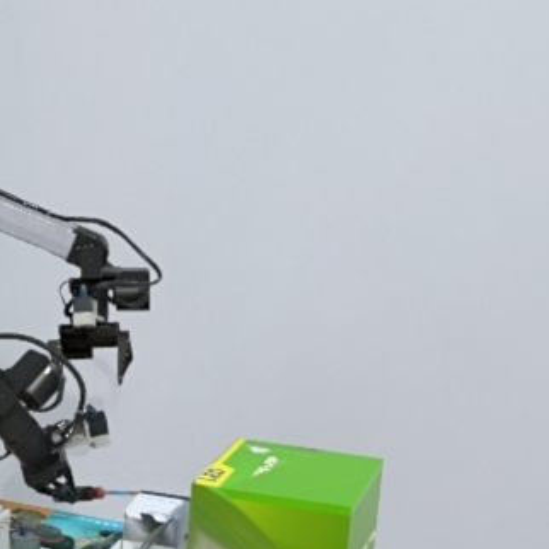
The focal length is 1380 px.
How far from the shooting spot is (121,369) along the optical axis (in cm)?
221.3

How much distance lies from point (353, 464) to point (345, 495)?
13.5 cm

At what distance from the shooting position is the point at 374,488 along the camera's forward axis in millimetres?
1958

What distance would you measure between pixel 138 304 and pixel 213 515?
55.8cm

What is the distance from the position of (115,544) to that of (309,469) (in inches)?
11.31

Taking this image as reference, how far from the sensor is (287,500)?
1.804 metres

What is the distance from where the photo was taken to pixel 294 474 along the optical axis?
1.896 m

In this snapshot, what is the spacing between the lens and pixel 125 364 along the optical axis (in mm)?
2253

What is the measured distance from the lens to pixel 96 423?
2026 mm

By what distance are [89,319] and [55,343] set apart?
94mm

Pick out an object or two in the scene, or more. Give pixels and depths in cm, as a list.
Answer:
- big green cardboard box (290, 527): 181.0 cm

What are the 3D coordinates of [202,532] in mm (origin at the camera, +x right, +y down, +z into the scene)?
(-96, 340, 1827)

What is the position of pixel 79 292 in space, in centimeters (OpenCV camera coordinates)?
(-31.2, 2.9, 219.5)

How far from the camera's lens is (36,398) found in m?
1.989

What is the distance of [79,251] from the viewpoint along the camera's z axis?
89.30 inches
